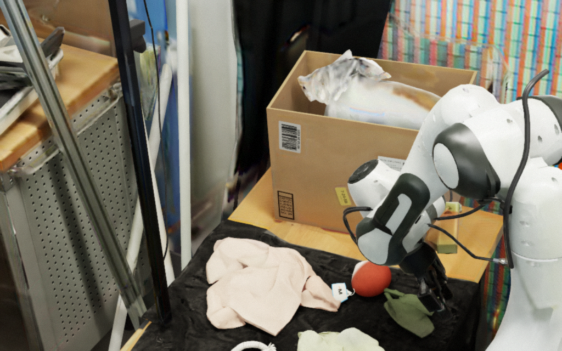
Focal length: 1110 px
If you stretched a string from the peach shirt at pixel (249, 265) straight to the leaning rail at pixel (134, 301), how long would it be?
2.6 ft
How far off is the peach shirt at pixel (249, 265) from whoever took this picture?
7.8 ft
Estimate how far from the lens the spot at (79, 165) is.
9.1 ft
